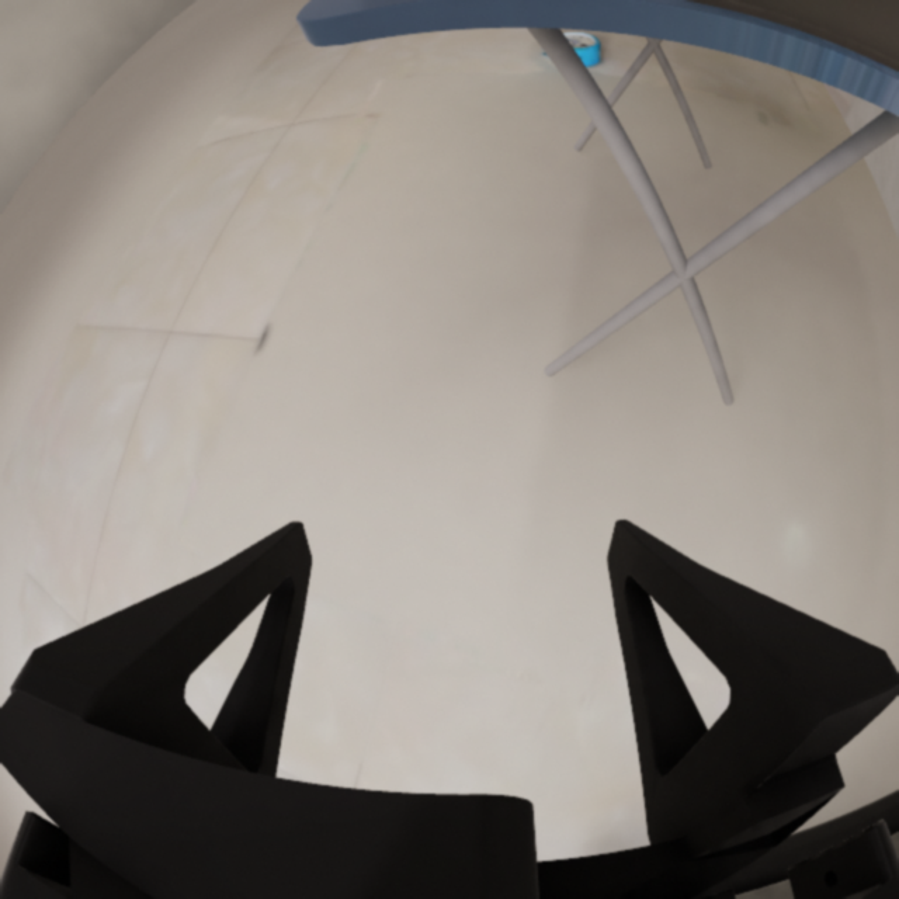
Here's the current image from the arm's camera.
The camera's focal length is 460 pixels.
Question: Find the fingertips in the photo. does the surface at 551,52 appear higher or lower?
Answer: In the photo, the surface at 551,52 appears higher than the fingertips.

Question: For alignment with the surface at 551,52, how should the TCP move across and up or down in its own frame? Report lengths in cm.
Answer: Move the gripper 4.5 cm right and 16.6 cm up.

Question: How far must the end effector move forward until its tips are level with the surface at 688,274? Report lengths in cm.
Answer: Approx. 24.6 cm.

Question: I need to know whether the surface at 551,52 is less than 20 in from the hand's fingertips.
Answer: Yes

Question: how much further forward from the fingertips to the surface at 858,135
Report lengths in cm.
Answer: Approx. 12.1 cm.

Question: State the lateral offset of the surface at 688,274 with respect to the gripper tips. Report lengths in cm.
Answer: Roughly 17.6 cm right.

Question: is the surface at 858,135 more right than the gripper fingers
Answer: Yes

